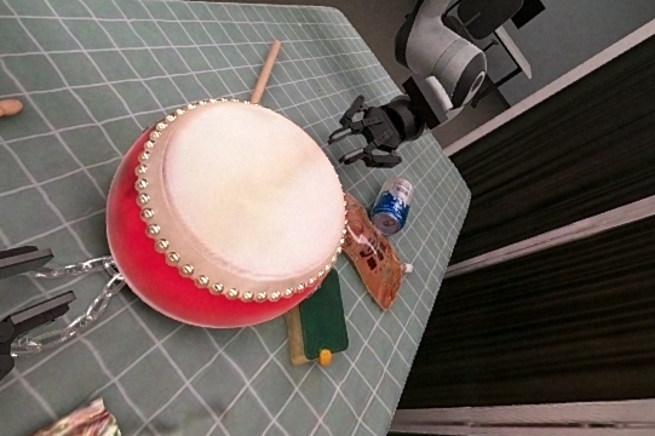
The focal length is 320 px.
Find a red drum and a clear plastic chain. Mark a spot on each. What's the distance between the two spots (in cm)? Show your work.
Red drum: pixel (225, 171), depth ≈ 29.5 cm
Clear plastic chain: pixel (46, 271), depth ≈ 27.5 cm
Offset across the image ≈ 16.8 cm
Depth offset = 29.5 − 27.5 = 2.0 cm
Straight-line distance = √(offset across the image² + depth offset²) = √(16.8² + 2.0²) = 16.9 cm
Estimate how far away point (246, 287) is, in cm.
26.7
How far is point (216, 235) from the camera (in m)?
0.26
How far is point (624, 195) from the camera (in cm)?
87.2
